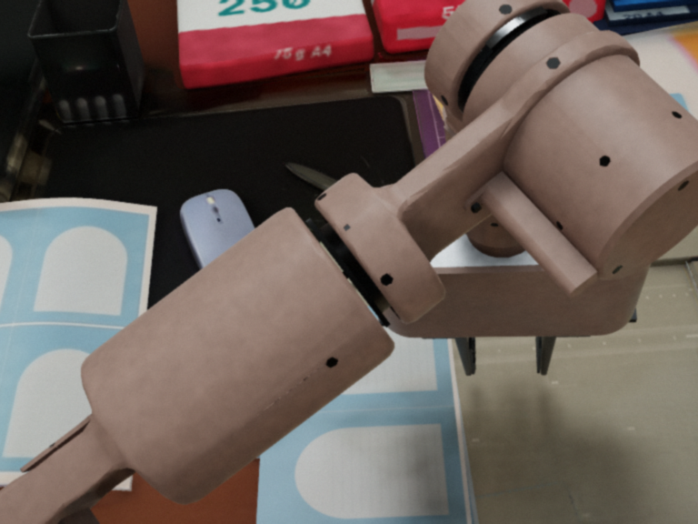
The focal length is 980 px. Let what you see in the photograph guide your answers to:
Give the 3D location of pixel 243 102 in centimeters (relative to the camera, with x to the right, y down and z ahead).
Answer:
(-11.2, -16.9, 103.1)

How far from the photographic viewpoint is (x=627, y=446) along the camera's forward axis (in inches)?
26.11

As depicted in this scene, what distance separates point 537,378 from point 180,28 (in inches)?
23.59

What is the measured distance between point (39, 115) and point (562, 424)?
65.9 centimetres

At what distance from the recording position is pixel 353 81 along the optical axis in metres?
1.04

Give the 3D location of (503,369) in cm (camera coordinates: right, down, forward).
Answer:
(11.3, 7.8, 71.4)

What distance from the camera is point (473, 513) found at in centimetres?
63.5

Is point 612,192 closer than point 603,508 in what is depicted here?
Yes

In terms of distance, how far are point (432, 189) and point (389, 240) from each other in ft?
0.08

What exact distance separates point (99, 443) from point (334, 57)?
0.78 meters

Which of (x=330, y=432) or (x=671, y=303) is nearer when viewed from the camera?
(x=330, y=432)

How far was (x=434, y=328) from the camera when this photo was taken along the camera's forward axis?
56.1cm

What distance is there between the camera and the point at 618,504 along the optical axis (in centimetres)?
63.4

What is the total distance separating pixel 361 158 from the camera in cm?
94.9

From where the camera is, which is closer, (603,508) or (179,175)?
(603,508)

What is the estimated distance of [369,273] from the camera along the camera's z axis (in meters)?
0.33

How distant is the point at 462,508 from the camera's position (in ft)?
2.08
